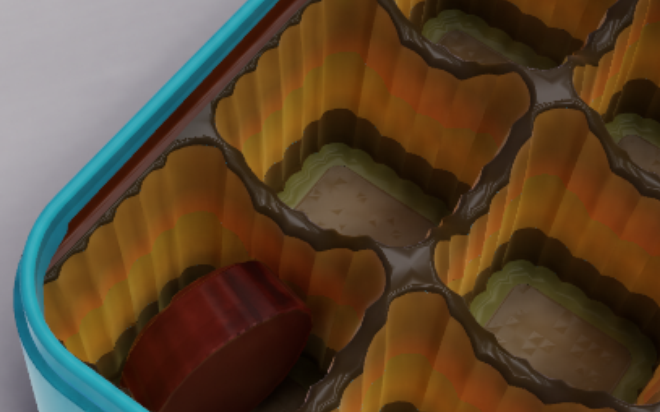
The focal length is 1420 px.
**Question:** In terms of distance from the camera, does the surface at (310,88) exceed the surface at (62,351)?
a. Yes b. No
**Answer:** a.

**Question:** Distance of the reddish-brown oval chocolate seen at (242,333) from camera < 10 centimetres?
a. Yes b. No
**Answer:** b.

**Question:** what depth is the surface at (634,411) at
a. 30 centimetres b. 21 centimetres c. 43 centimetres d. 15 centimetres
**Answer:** b.

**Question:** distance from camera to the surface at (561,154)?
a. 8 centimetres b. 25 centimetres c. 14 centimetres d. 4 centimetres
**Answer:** b.

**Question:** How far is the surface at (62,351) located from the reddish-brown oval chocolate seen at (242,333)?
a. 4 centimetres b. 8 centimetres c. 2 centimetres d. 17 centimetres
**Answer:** a.

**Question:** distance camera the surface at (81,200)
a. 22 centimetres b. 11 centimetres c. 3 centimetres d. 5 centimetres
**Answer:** a.

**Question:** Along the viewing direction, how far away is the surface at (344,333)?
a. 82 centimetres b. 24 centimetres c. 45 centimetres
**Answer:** b.

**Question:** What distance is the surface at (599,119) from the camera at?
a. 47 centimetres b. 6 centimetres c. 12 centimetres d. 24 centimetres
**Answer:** d.

